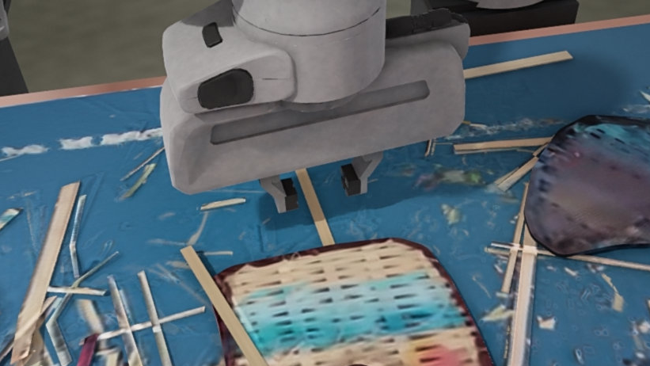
1. Kindly provide the distance between the long wooden strip at <42, 267> and the black rimmed woven panel at <577, 204>. Tell me briefly.
approx 393 millimeters
2. From where the camera is, is the long wooden strip at <42, 267> the more distant one compared to the spot at <571, 132>? (yes/no)
No
3. How far is the spot at <591, 163> located from the spot at <332, 285>? Tell me briefly.
Looks like 233 millimeters.
4. Give me the depth of the spot at <309, 323>. Tell me briefly.
Depth: 486 millimeters.
5. What's the camera's distance to the spot at <537, 225>? Tell me briefly.
537 millimeters from the camera.
